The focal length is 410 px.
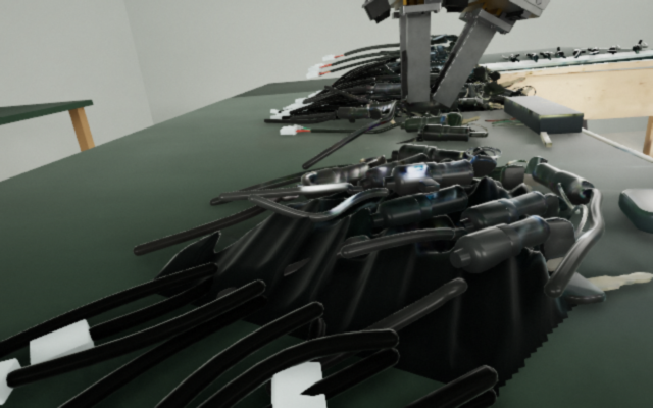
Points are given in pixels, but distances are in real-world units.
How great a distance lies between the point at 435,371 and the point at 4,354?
0.192 m

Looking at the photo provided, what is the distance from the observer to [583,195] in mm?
280

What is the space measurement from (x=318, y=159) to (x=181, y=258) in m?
0.206

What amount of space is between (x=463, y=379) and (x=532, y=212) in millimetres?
157

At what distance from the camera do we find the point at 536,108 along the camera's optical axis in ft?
1.819

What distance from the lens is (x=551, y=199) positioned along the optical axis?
0.269 meters

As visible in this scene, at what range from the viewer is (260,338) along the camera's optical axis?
0.558 ft

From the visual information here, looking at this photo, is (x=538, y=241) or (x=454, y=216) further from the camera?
(x=454, y=216)

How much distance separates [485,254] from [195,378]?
0.143 meters

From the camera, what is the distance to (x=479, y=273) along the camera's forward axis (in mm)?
214

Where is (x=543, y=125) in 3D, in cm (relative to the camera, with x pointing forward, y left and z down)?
(51.2, -27.1, -9.8)

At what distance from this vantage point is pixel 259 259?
0.774 ft

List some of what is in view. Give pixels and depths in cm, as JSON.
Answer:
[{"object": "ignition switch", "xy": [420, 105], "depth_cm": 46.4}]

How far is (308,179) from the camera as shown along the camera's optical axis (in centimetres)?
30.4

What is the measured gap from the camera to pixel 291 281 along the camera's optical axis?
0.752 ft

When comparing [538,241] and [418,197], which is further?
[418,197]

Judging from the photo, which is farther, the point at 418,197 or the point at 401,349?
the point at 418,197

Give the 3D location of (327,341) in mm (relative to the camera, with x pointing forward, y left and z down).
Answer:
(163, 0, 55)
